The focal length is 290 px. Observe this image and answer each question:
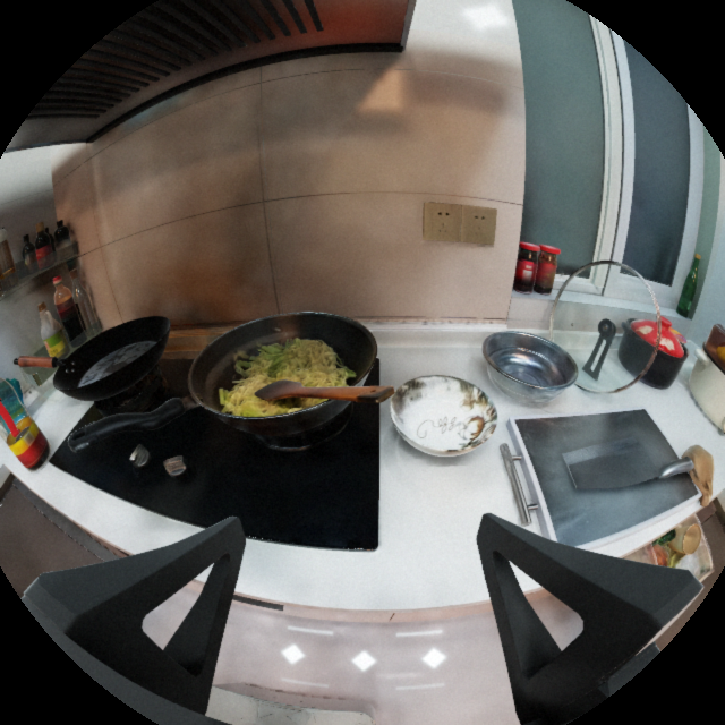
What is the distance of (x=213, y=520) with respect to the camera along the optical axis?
1.074 feet

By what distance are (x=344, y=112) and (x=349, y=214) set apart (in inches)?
9.43

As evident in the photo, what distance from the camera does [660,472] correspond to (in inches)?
11.26

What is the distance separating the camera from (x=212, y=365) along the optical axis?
469 millimetres

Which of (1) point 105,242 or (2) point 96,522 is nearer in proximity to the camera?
(2) point 96,522

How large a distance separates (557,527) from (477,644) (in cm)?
84.4

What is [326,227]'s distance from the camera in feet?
1.936

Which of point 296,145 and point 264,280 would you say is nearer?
point 296,145

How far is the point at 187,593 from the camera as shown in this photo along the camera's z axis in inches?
29.28

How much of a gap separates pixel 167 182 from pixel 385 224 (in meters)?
0.573

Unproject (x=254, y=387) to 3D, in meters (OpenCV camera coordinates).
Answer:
(-0.181, 0.043, 0.456)

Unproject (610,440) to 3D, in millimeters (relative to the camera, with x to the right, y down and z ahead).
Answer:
(471, 148, 388)

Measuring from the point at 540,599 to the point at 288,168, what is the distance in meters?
1.611

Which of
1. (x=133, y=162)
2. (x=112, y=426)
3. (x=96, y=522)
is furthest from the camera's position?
(x=133, y=162)

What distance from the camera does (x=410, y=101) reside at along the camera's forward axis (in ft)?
1.373

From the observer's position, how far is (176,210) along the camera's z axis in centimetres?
55.0

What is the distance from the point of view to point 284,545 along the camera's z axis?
12.47 inches
